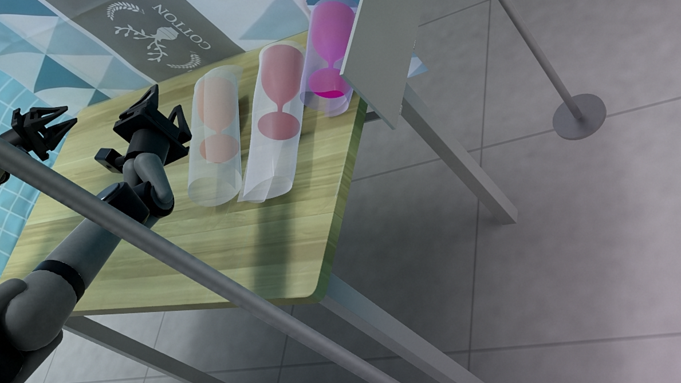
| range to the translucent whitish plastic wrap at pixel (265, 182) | 4.2ft. |
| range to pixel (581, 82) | 6.3ft. |
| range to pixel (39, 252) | 5.5ft. |
